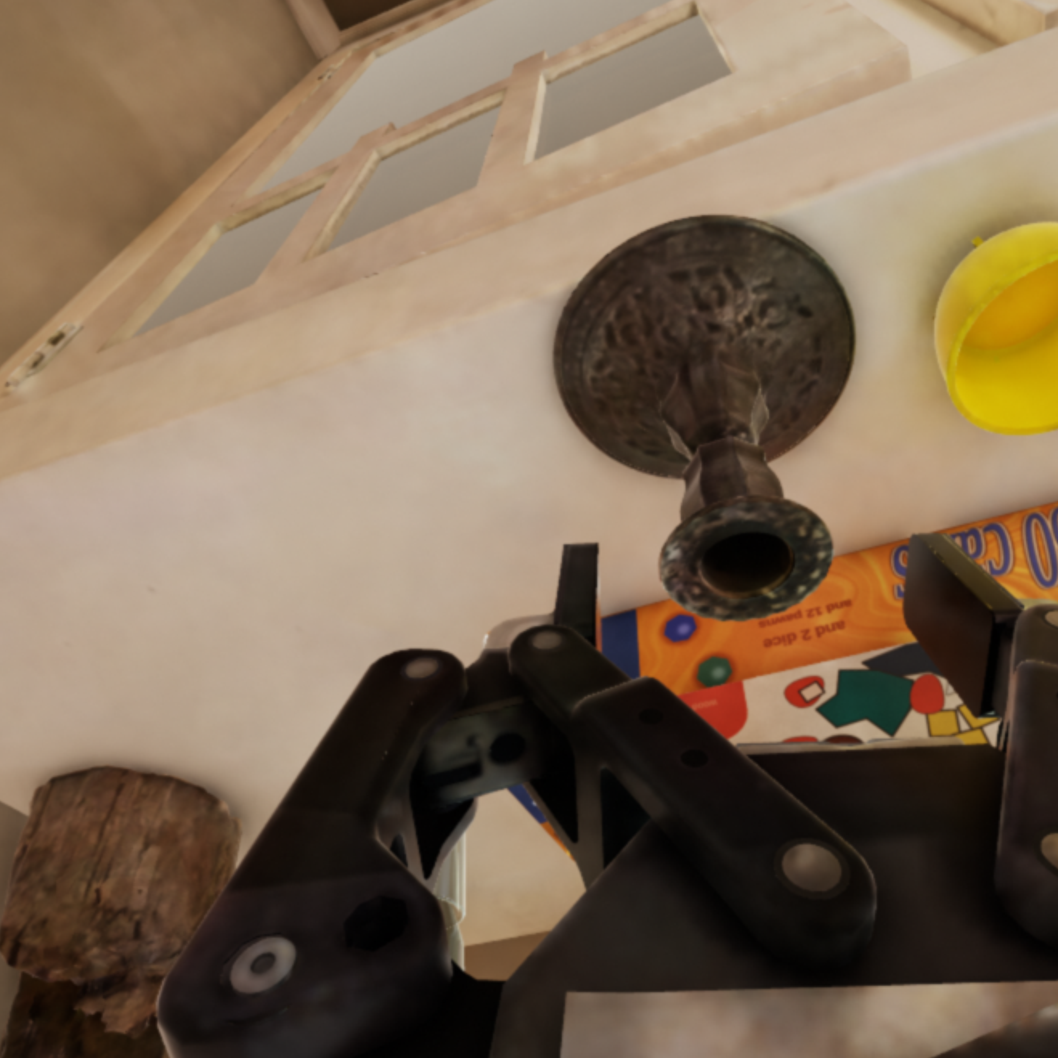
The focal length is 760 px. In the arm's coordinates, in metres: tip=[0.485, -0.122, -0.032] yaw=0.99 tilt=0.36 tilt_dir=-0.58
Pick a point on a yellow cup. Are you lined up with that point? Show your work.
Yellow cup: pixel (997, 339)
Spot straight below the gripper: (729, 482)
Offset right in the image: about 0.093 m
Offset up in the image: about 0.004 m
Image right, in the arm's axes = (cos(yaw), sin(yaw)) = (cos(0.99), sin(0.99)) = (0.549, 0.836)
Image up, in the arm's axes = (-sin(yaw), cos(yaw)) = (-0.836, 0.549)
Move = offset right * image right + offset up * image up = 0.093 * (0.549, 0.836) + 0.004 * (-0.836, 0.549) = (0.048, 0.080) m
Target = tip + move = (0.485, -0.122) + (0.048, 0.080) = (0.533, -0.042) m
Distance to move = sqrt(0.048^2 + 0.080^2) = 0.093 m
Lined up (within 0.02 m)? 0.093 >= 0.02, so no
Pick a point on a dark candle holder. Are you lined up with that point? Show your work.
Dark candle holder: pixel (654, 374)
Spot straight below the gripper: (729, 482)
Offset right in the image: about -0.017 m
Offset up in the image: about 0.003 m
Image right, in the arm's axes = (cos(yaw), sin(yaw)) = (cos(0.99), sin(0.99)) = (0.549, 0.836)
Image up, in the arm's axes = (-sin(yaw), cos(yaw)) = (-0.836, 0.549)
Move = offset right * image right + offset up * image up = -0.017 * (0.549, 0.836) + 0.003 * (-0.836, 0.549) = (-0.012, -0.013) m
Target = tip + move = (0.485, -0.122) + (-0.012, -0.013) = (0.473, -0.135) m
Distance to move = sqrt((-0.012)^2 + (-0.013)^2) = 0.018 m
Lined up (within 0.02 m)? 0.018 < 0.02, so yes
